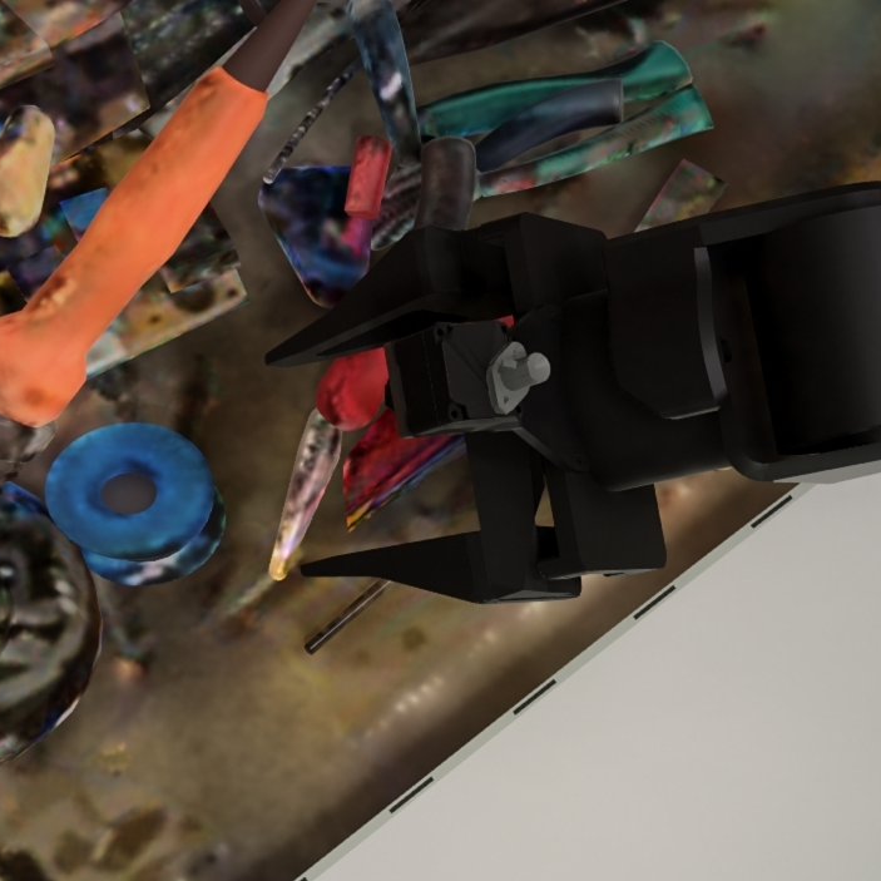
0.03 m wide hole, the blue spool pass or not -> No.
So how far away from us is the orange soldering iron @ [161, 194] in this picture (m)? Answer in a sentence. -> The image puts the orange soldering iron @ [161, 194] at a depth of 0.716 m.
